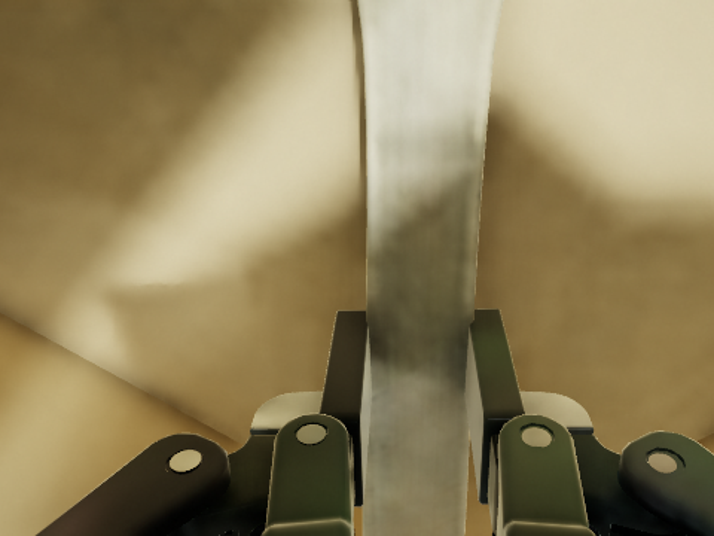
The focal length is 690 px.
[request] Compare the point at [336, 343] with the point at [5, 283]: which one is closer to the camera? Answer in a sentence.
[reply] Of the point at [336, 343] and the point at [5, 283], the lower depth value goes to the point at [336, 343].
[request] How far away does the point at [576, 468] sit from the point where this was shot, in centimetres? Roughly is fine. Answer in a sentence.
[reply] The z-distance from the camera to the point at [576, 468] is 10 cm.
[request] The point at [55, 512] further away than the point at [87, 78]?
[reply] Yes.
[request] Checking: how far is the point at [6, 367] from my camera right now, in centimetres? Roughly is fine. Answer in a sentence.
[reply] The distance between the camera and the point at [6, 367] comes out to 20 cm.
